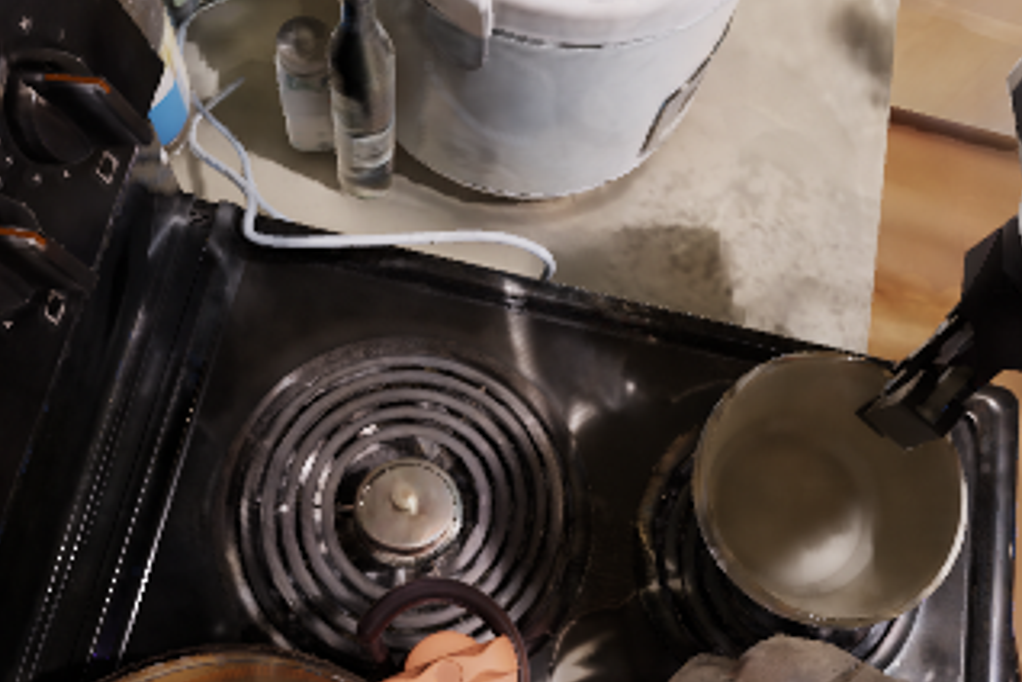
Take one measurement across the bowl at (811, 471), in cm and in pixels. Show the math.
Physical span ≈ 15.3 cm
Edge pixels: (729, 392), (931, 594)
Span in the image = √((931 - 729)² + (594 - 392)²) = 286 px
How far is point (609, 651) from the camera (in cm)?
61.9
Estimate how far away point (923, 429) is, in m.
0.498
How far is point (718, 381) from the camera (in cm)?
68.2
